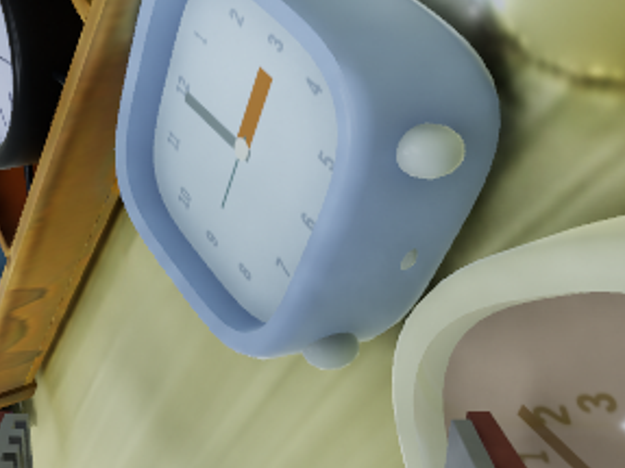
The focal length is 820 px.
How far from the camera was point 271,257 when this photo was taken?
19.7 cm

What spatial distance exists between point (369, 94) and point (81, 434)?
299mm

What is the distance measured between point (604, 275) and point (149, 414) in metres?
0.242

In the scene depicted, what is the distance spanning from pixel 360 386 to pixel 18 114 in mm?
140

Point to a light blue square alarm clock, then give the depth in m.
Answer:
[329,159], 0.174 m

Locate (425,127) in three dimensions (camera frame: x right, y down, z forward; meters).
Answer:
(0.021, -0.020, 0.159)

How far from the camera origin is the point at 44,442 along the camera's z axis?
441mm

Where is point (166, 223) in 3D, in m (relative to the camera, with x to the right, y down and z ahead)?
(-0.041, -0.003, 0.225)

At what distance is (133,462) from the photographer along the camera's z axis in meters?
0.356

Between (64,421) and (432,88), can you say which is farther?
(64,421)

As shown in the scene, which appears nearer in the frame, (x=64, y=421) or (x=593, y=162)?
(x=593, y=162)

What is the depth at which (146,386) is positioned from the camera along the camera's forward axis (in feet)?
1.087

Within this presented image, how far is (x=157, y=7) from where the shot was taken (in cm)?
19.8

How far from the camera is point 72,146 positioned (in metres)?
0.265

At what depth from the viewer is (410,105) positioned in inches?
6.26

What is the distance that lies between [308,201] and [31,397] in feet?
1.035

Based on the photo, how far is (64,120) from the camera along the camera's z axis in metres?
0.250
